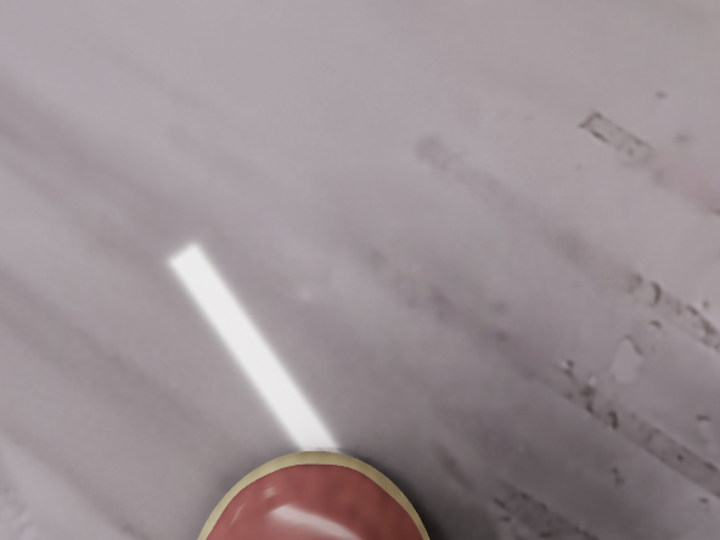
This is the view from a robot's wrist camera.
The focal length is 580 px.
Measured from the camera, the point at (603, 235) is 216 mm away.
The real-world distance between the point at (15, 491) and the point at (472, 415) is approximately 168 mm.
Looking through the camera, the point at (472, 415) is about 209 mm away.
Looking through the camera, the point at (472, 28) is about 231 mm away.
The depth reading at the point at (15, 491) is 214 mm.
